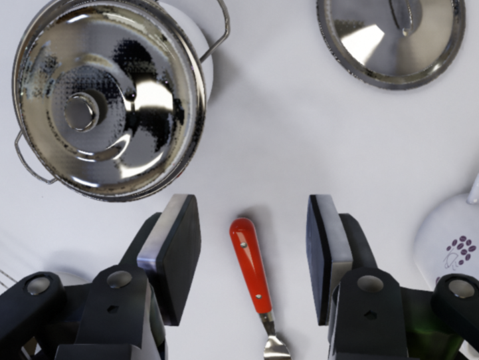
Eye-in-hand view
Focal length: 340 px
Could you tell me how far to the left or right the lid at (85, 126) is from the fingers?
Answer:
From here, 64 millimetres left.
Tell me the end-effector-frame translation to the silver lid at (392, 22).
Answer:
You'd move 79 millimetres right, 69 millimetres up and 104 millimetres forward.
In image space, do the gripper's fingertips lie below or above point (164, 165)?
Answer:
In the image, the gripper's fingertips are below point (164, 165).
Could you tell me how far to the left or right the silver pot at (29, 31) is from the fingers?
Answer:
From here, 102 millimetres left.
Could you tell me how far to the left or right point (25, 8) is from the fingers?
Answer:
From here, 160 millimetres left.
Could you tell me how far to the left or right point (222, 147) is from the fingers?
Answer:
From here, 24 millimetres left.
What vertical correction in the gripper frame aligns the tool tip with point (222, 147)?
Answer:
In the gripper frame, the vertical correction needed to align with point (222, 147) is 11 millimetres down.
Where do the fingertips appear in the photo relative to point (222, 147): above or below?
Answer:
In the photo, the fingertips are below point (222, 147).
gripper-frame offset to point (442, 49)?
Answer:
In the end effector's own frame, reaching point (442, 49) takes a move of 116 millimetres right, 57 millimetres up and 108 millimetres forward.
